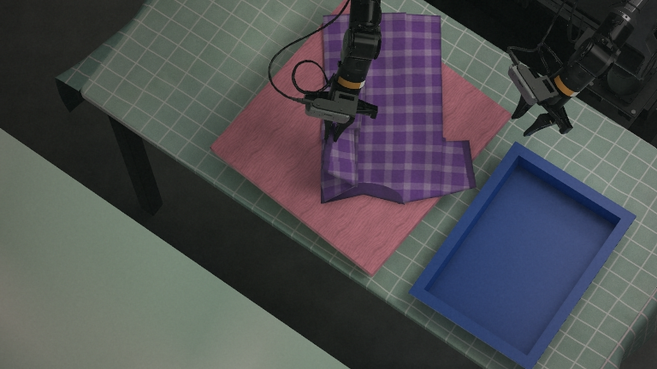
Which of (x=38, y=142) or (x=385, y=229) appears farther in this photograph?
(x=38, y=142)

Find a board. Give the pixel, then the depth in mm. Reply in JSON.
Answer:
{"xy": [291, 149], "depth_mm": 4531}

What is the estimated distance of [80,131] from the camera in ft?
17.942

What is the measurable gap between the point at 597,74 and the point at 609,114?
1.011m

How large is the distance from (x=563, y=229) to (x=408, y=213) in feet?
1.049

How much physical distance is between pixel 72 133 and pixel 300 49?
1040mm

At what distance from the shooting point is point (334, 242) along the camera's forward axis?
4461 millimetres

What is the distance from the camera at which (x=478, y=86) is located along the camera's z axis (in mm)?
4657

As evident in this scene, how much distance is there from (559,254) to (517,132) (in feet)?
0.904

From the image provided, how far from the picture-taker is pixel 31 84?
18.099 feet

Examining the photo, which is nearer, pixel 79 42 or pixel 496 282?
pixel 496 282

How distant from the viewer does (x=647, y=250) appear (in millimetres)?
4521

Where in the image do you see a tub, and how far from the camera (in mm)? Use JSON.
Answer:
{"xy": [497, 244], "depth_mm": 4533}

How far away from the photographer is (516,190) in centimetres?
457.1

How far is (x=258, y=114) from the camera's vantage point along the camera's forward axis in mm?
4561

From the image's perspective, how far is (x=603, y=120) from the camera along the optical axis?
4.620m

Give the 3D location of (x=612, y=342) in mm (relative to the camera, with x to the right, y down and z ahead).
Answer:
(558, 312, 4458)

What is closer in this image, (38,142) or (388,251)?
(388,251)

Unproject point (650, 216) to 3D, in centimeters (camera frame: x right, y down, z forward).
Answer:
(64.5, 6.4, 454.5)
